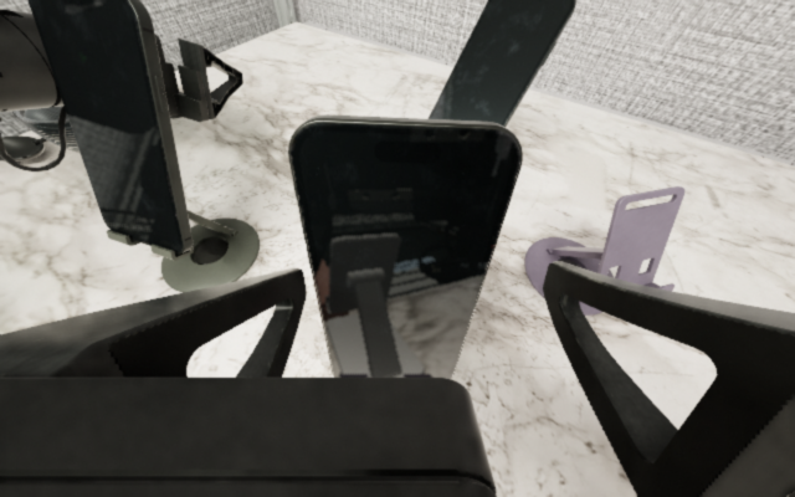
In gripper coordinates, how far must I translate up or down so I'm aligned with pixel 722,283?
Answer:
down: 8.4 cm
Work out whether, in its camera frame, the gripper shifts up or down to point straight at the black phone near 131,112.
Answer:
up
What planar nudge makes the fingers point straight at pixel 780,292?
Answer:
right: 36.7 cm / down: 9.0 cm
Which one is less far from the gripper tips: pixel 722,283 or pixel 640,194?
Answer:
pixel 640,194
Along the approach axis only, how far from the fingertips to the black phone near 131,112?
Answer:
approximately 7.5 cm
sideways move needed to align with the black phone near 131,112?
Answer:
left: 16.3 cm
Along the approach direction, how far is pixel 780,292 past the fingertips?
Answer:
approximately 12.4 cm
